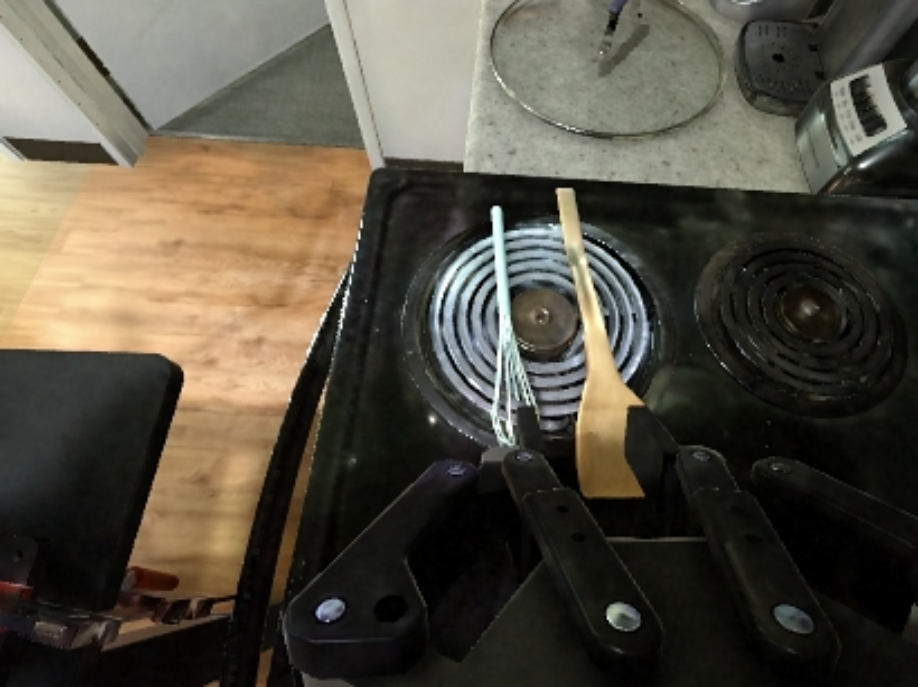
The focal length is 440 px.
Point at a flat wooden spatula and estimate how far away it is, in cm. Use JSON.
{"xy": [603, 415], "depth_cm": 34.5}
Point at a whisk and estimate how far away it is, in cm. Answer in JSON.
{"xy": [502, 296], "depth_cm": 37.0}
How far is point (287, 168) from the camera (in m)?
1.640
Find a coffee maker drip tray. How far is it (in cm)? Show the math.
Location: (787, 61)
Opposite edges: (747, 61), (818, 61)
Apparent size = 818 - 747 = 71 px
Actual size ~ 9.4 cm
Distance = focal length * actual size / apparent size = 440 * 9.4 / 71 = 58.3 cm
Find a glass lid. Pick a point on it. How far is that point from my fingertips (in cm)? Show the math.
Where the fingertips would meet: at (581, 429), depth ~ 16.8 cm
Glass lid: at (565, 72), depth ~ 54.6 cm
Ahead = object depth - fingertip depth = 54.6 - 16.8 = 37.8 cm
Right of the fingertips ~ 6.1 cm
Down from the fingertips ~ -39.4 cm
Straight-line distance = sqrt(ahead**2 + right**2 + down**2) = sqrt(37.8**2 + 6.1**2 + (-39.4)**2) = 54.9 cm
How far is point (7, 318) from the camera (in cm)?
139.3
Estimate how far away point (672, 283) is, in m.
0.414
